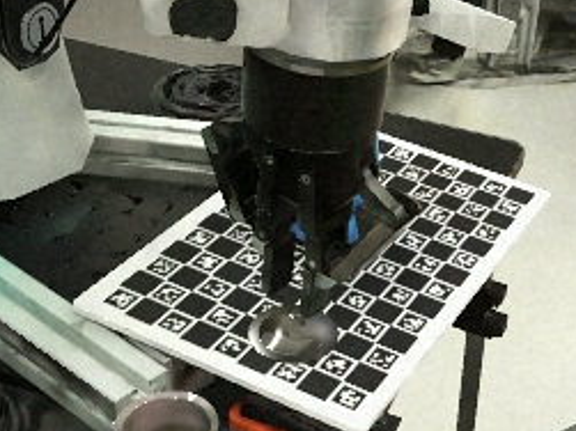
**Question:** Which has more distance from the camera: pixel [203, 102] or pixel [531, 234]? Tell me briefly.
**Answer:** Pixel [531, 234] sits farther back.

**Question:** Along the viewing direction, how far away is pixel [377, 324]? Tell me briefly.
**Answer:** It's 67.2 cm away.

**Question:** Which is further into the scene, pixel [148, 361] or pixel [561, 244]? Tell me briefly.
**Answer:** Pixel [561, 244], I'd say.

**Question:** Given pixel [262, 406] and pixel [517, 418], return the one closer to the camera. Tell me briefly.
**Answer:** Pixel [262, 406] is closer to the camera.

**Question:** Estimate the true distance between pixel [203, 102] and pixel [262, 406]. Tell me briefly.
**Answer:** 39.7 cm

**Question:** How far from pixel [148, 361] is pixel [531, 234]? Tell me briefly.
**Answer:** Straight line: 169.6 cm.

